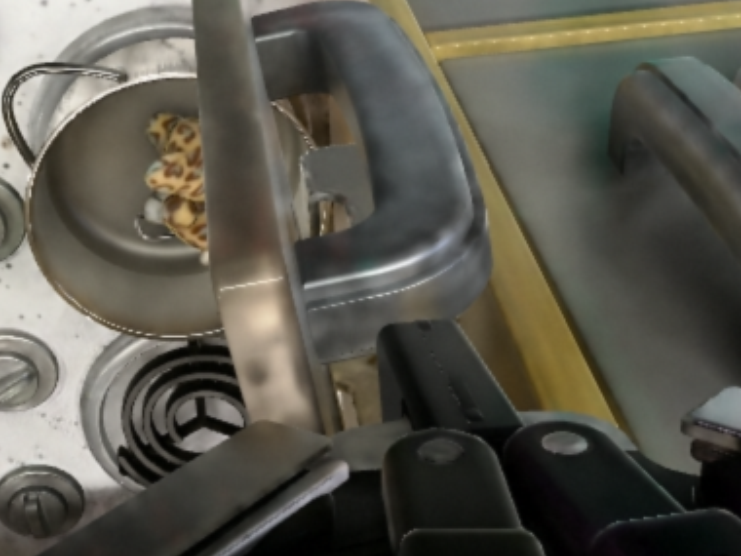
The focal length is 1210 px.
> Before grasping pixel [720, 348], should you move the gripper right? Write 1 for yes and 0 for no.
1
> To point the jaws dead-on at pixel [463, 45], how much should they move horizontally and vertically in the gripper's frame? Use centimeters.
right 5.3, up 1.6
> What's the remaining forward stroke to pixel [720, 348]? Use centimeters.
5.8
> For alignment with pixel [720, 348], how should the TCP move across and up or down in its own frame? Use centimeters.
right 7.2, down 2.0
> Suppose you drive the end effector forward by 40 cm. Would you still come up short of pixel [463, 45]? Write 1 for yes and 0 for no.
0
